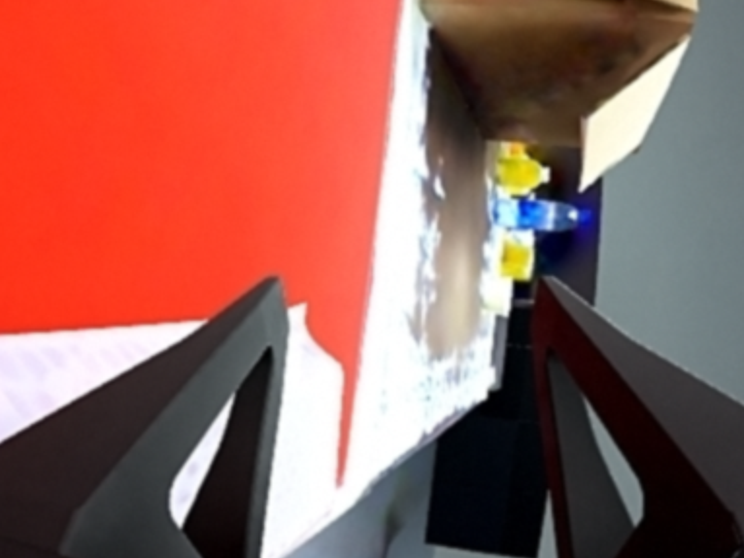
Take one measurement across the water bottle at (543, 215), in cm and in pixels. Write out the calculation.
True size ≈ 20.2 cm
Opposite edges: (493, 212), (588, 218)
Size in the image = √((588 − 493)² + (218 − 212)²) = 95 px
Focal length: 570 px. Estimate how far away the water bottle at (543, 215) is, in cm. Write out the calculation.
Distance = focal length × true size ÷ size in the image = 570 × 20.2 ÷ 95 = 121.2 cm
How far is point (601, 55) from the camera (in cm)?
58.7
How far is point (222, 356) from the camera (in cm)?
8.0
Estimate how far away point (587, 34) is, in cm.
54.3
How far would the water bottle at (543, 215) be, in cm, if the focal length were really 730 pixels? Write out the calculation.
Distance = focal length × true size ÷ size in the image = 730 × 20.2 ÷ 95 = 155.2 cm
